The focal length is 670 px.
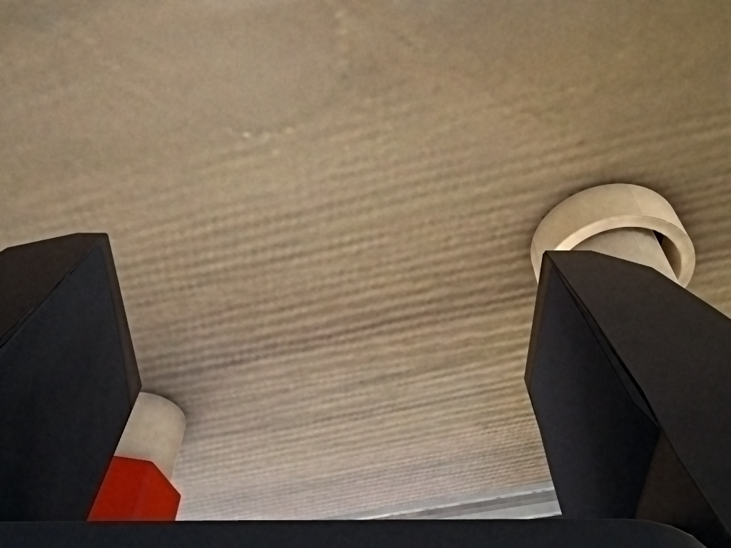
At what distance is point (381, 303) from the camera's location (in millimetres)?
220

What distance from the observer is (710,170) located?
185 millimetres

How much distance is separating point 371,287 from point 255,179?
52 mm

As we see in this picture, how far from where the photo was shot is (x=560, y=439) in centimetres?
7.6

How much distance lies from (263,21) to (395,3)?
3.2cm

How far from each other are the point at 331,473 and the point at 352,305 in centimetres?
10.0

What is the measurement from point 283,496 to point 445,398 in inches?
3.80

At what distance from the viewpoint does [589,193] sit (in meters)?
0.187

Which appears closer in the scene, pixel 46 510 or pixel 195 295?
pixel 46 510

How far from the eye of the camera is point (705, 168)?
7.27 inches

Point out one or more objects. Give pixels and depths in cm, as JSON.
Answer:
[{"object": "wooden ring", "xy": [629, 203], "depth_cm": 18.0}]

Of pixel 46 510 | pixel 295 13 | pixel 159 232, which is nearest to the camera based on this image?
pixel 46 510

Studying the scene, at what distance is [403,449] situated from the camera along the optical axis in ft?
0.898

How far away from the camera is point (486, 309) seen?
0.221 meters

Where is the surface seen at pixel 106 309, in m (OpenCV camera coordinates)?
(-0.031, 0.004, 0.081)

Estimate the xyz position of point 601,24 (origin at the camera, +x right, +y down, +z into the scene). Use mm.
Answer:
(56, -59, 159)

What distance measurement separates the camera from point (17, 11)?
15.9cm
